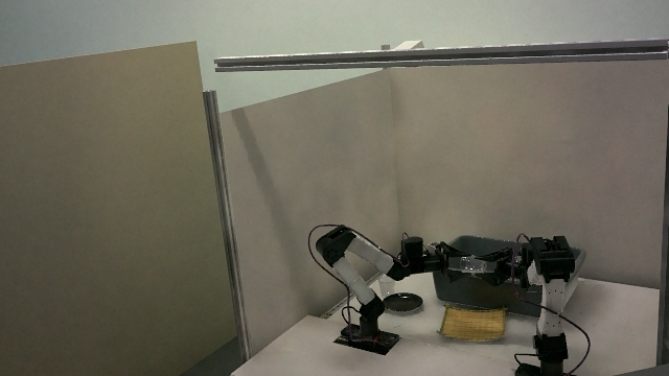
The segment joining the black plate @ (398, 300) and the woven square mat @ (462, 329) has a length of 1.1 feet.
The distance between the lens and the spot at pixel (227, 359) is 12.1 feet.
Out of the spot at pixel (539, 54) and the woven square mat @ (462, 329), closest to the camera is the spot at pixel (539, 54).
